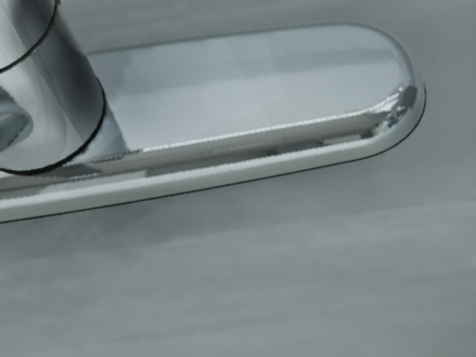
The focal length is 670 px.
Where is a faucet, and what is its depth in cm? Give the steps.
Position in the image: (75, 158)
Edge pixels: (27, 112), (423, 112)
Apparent span = 423 - 27 = 396 px
Physical span ≈ 12.0 cm
Distance from the camera = focal length * physical span / apparent span = 670 * 12.0 / 396 = 20.3 cm
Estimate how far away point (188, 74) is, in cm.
22.0
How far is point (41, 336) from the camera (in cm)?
21.0
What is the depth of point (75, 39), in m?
0.19
